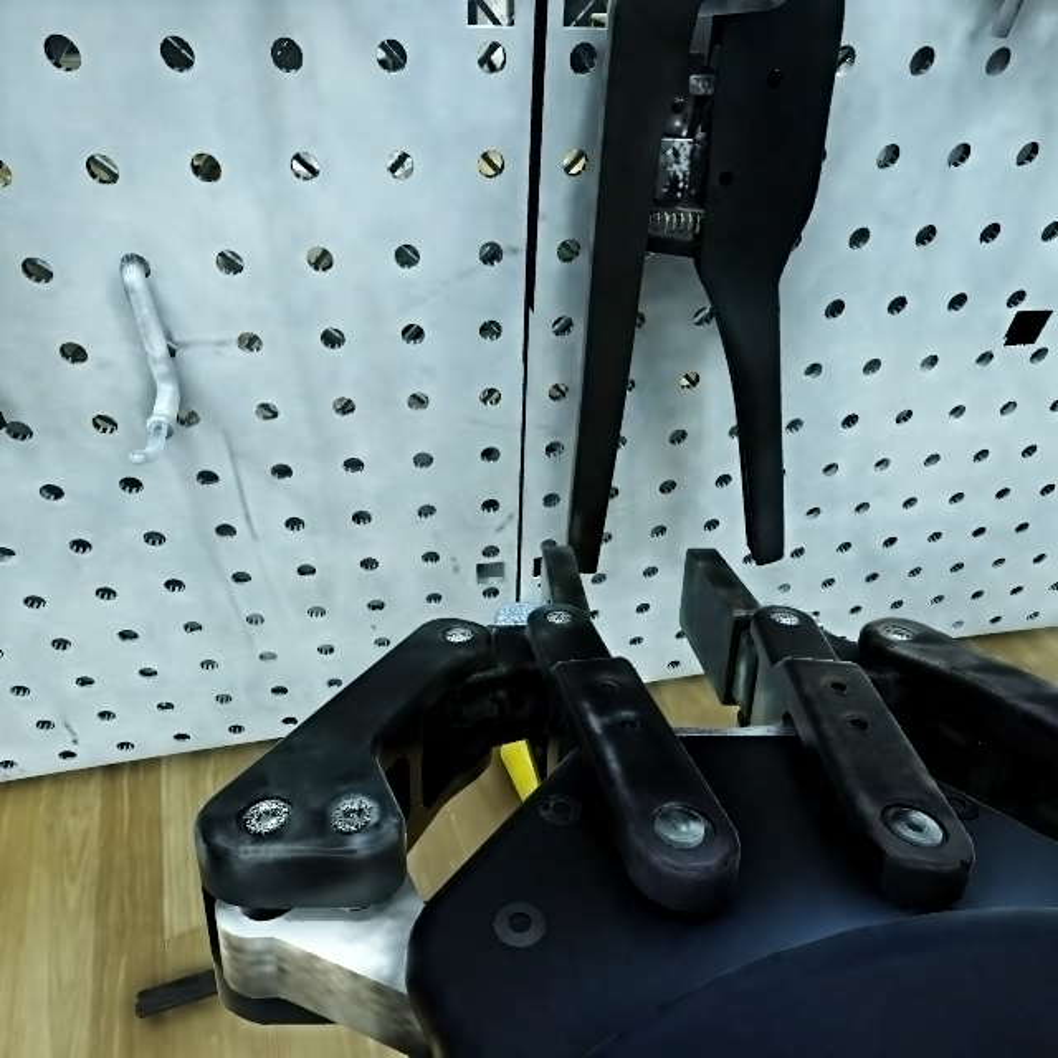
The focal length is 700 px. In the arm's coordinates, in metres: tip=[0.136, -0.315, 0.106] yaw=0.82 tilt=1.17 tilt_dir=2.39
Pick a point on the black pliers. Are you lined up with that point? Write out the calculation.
Black pliers: at (731, 154)
Where the gripper would land if lowered straight down: (570, 866)
Error right in the picture ≈ 0.027 m
Error up in the picture ≈ 0.074 m
Picture right, in the arm's axes = (cos(yaw), sin(yaw)) = (cos(0.82), sin(0.82)) = (0.682, 0.731)
Picture up, in the arm's axes = (-sin(yaw), cos(yaw)) = (-0.731, 0.682)
Move = error right · picture right + error up · picture up = 0.027 · (0.682, 0.731) + 0.074 · (-0.731, 0.682) = (-0.036, 0.070) m
Goal = tip + move = (0.136, -0.315) + (-0.036, 0.070) = (0.100, -0.245) m
Length of the move = √((-0.036)² + 0.070²) = 0.079 m
Lined up (within 0.02 m)? 0.079 ≥ 0.02, so no
